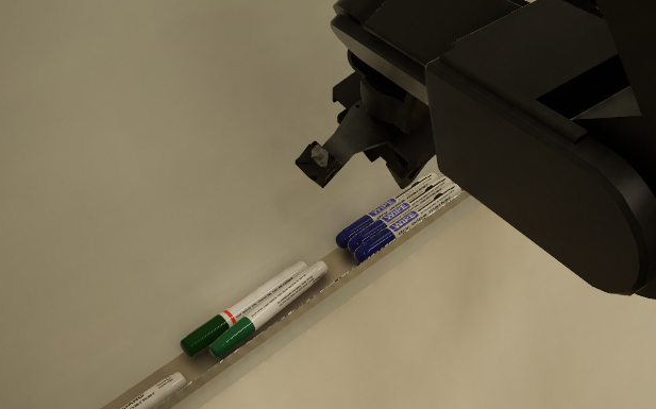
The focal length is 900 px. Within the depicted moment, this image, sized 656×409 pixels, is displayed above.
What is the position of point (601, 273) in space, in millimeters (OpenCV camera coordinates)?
(135, 34, 446)

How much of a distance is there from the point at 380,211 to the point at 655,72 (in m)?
0.53

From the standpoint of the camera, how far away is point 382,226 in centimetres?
87.2

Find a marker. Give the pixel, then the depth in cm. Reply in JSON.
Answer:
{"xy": [403, 223], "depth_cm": 86.4}

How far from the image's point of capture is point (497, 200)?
0.50 meters

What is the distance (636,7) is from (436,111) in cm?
16.5

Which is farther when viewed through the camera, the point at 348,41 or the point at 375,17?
the point at 348,41

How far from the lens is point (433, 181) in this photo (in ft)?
3.07

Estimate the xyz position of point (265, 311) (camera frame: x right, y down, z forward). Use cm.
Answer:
(-5.5, 9.5, 79.7)

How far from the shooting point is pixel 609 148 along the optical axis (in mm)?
426

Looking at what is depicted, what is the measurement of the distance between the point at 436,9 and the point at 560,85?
0.453 ft

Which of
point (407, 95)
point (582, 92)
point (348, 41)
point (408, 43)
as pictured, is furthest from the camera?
point (407, 95)

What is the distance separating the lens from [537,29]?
0.50 metres

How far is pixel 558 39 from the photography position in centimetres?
49.0

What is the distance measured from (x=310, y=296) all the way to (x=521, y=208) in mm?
368

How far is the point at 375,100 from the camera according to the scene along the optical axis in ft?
2.34

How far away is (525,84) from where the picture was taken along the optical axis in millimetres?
465

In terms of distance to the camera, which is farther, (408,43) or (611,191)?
(408,43)
